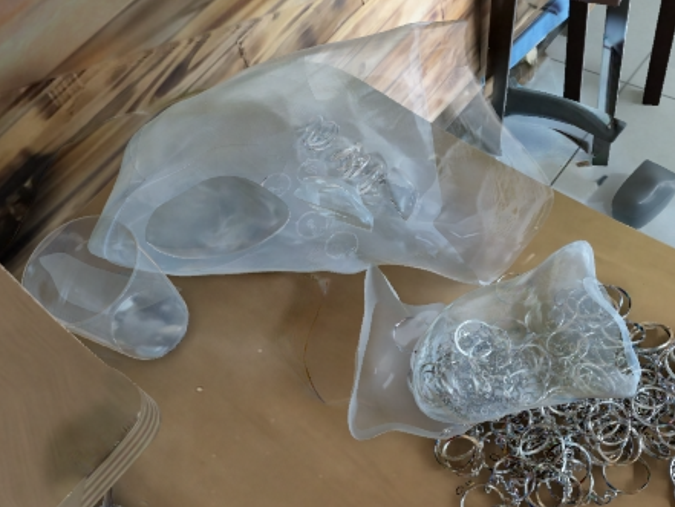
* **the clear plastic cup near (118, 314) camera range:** 42.3 cm
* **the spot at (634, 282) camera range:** 42.9 cm
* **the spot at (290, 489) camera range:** 40.2 cm
